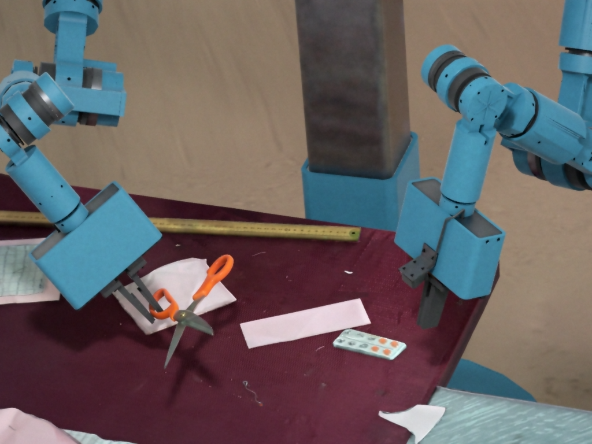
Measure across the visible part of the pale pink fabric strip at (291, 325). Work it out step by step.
Actual span ≈ 16.2 cm
Endpoints: (244, 336), (365, 310)
Span in pixels = √((365 - 244)² + (336 - 310)²) = 124 px
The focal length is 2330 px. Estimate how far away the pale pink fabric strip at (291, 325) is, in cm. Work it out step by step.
Distance = focal length × actual span / span in pixels = 2330 × 16.2 / 124 = 304.4 cm
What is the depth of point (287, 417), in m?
2.868
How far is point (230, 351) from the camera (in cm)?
299.3
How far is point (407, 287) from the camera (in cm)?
308.4
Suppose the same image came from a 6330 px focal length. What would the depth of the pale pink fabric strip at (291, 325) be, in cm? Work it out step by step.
Distance = focal length × actual span / span in pixels = 6330 × 16.2 / 124 = 827.0 cm
